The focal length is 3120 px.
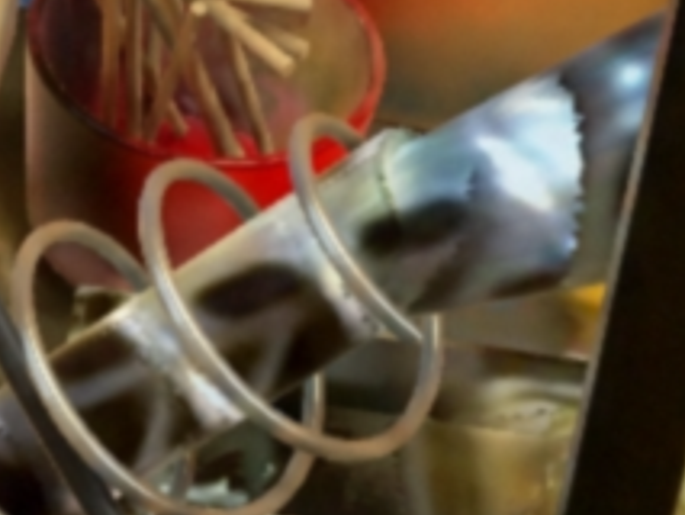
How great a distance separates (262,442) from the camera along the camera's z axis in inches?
17.09

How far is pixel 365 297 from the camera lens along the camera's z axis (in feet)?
1.10

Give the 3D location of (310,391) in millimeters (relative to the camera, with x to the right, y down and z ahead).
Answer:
(-4, 16, 378)

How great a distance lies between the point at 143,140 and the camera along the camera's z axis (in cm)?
44.4

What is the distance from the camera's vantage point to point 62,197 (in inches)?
17.45

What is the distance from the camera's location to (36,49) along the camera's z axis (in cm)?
43.6

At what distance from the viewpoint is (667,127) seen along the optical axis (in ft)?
0.80

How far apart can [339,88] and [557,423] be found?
0.06 meters

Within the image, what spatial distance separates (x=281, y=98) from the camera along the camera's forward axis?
473 millimetres

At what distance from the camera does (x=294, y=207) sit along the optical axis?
349mm

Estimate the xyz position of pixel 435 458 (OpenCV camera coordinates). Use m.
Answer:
(0.013, 0.028, 0.438)

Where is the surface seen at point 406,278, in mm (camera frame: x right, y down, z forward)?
(7, 2, 342)

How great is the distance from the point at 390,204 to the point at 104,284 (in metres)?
0.12

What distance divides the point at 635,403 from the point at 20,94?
23.4cm

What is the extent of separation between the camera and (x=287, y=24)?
46.6 cm
